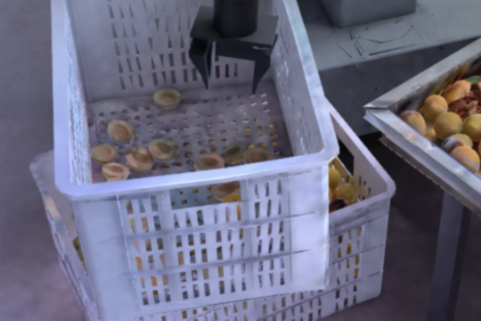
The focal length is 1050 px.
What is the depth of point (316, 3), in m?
2.077
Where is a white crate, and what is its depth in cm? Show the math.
Position in the image: (124, 268)
Opposite edges: (54, 161), (337, 155)
Apparent span = √((337 − 54)² + (161 − 155)²) = 283 px
Real span ≈ 35.7 cm
Depth = focal length × real span ÷ apparent span = 1050 × 35.7 ÷ 283 = 132.5 cm
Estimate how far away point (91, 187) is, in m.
1.295
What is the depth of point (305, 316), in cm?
179.8
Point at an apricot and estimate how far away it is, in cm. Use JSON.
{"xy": [456, 90], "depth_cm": 158.3}
